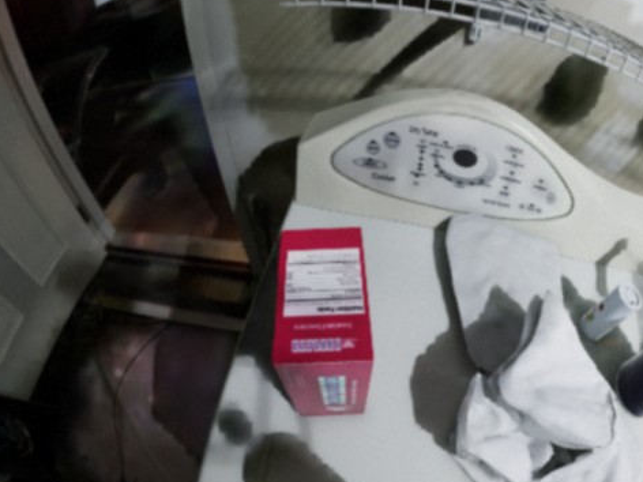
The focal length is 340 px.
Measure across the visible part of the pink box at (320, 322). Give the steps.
Physical size ≈ 6.5 cm
Opposite edges: (275, 324), (370, 320)
Size in pixels = √((370 - 275)² + (324 - 320)²) = 95 px
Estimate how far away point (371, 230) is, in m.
0.469
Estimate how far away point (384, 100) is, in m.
0.424
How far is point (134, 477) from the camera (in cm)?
97.9
